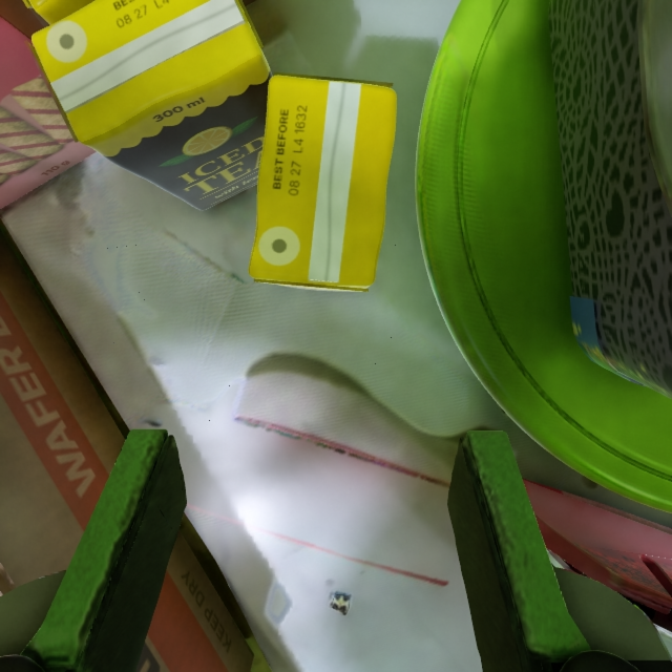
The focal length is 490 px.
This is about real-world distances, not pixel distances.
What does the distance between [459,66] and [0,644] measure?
22.4 cm

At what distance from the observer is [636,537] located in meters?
0.258

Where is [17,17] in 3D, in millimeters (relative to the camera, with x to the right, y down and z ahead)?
(-114, -114, 174)

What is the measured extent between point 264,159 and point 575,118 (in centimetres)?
11.2

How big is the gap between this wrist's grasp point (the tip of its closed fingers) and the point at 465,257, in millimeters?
134

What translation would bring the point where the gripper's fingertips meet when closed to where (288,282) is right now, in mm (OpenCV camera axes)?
(-11, -41, 52)

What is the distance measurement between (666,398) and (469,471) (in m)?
0.176

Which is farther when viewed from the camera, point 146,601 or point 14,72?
point 14,72

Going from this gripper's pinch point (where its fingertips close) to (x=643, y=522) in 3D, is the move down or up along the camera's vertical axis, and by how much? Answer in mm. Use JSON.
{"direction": "down", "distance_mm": 84}

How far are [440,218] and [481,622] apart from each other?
160 mm

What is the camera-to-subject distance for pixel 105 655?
66mm

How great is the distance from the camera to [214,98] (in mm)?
157

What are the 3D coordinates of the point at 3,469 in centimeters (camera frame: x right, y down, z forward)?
(-14.4, 5.8, 21.1)

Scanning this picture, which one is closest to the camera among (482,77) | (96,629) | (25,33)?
(96,629)

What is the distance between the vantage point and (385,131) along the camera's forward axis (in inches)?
5.79

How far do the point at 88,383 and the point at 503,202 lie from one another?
25.9 centimetres

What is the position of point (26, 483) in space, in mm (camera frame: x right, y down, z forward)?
(-139, 66, 219)

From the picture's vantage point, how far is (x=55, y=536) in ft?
0.717

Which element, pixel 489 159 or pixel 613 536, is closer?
pixel 489 159

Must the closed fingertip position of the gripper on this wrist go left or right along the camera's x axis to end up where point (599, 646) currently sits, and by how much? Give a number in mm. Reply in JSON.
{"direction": "right", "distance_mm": 38}

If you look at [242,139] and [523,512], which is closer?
[523,512]

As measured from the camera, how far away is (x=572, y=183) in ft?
0.600

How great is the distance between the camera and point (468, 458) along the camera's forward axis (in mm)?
86

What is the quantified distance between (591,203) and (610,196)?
1.5cm

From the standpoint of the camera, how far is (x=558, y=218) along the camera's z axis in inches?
8.07

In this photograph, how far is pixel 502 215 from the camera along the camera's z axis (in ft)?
0.672

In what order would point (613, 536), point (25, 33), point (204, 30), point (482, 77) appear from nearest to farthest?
point (204, 30) < point (25, 33) < point (482, 77) < point (613, 536)
